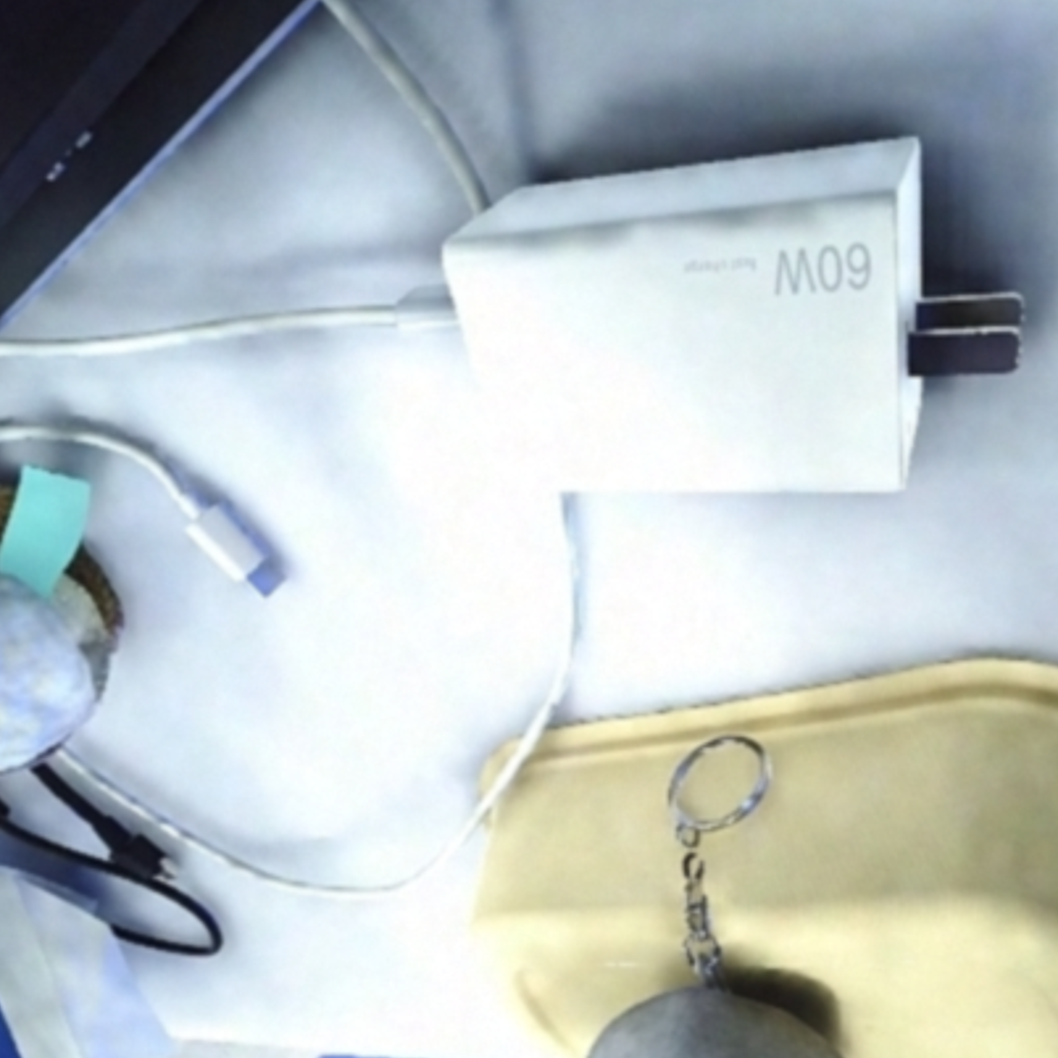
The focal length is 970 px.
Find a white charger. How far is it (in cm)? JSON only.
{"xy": [740, 348], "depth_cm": 13.8}
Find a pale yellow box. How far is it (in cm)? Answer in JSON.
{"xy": [1043, 801], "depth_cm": 18.3}
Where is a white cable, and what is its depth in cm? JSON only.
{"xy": [367, 319], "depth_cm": 17.0}
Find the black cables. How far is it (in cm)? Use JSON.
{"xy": [135, 851], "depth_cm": 34.8}
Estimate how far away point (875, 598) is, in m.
0.197
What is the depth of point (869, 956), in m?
0.187
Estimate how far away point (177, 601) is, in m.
0.264
